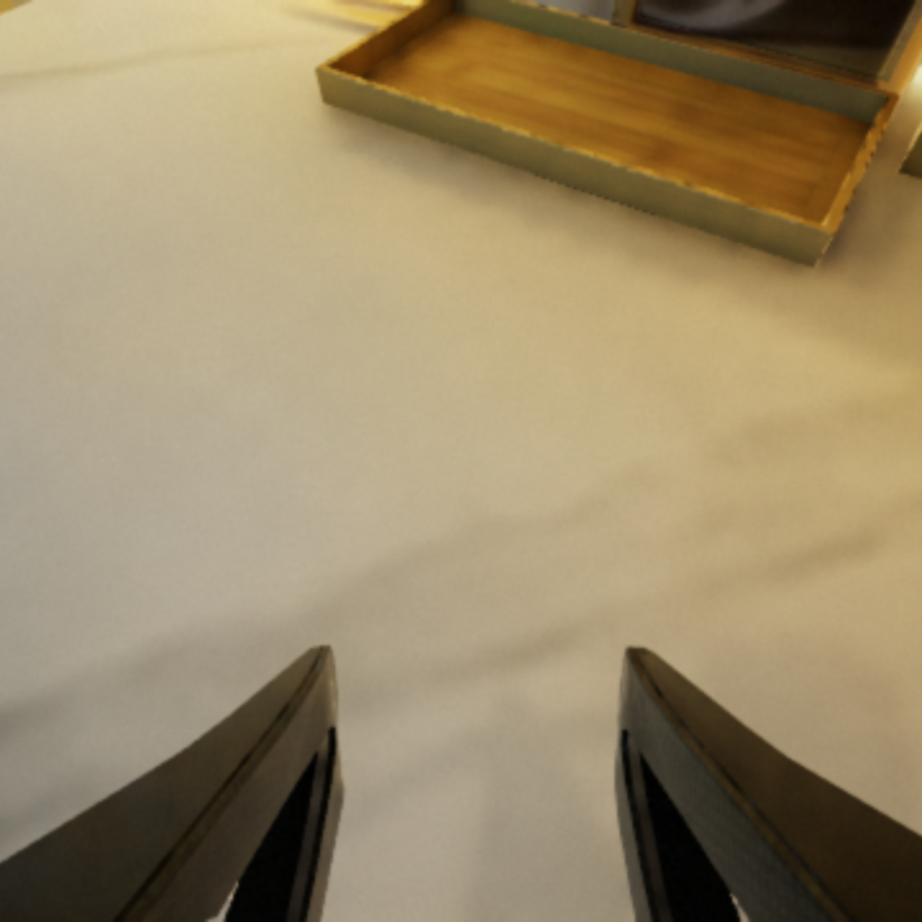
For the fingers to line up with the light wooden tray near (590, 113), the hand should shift 7 centimetres to the right.
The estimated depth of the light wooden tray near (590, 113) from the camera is 36 centimetres.
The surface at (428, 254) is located 24 centimetres from the end effector's fingertips.
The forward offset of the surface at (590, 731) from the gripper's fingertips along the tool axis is 6 centimetres.
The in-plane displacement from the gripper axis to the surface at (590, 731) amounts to 3 centimetres to the right and 7 centimetres down.
